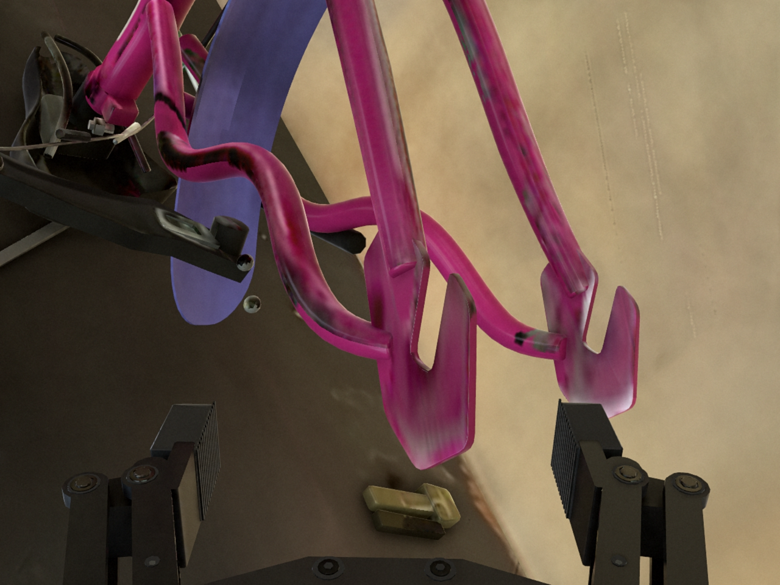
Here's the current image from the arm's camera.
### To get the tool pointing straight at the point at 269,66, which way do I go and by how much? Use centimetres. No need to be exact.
Slide 7cm left and 2cm up.

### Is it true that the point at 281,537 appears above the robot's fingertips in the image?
No.

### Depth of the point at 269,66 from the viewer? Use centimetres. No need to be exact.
Depth: 46cm.

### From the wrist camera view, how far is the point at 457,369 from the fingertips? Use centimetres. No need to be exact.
roughly 9cm

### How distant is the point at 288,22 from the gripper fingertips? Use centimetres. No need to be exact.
It's 33cm.

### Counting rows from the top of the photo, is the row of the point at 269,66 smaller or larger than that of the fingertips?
The row number is smaller for the point at 269,66.

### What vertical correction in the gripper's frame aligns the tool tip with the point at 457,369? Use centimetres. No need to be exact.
You'd move 3cm down.

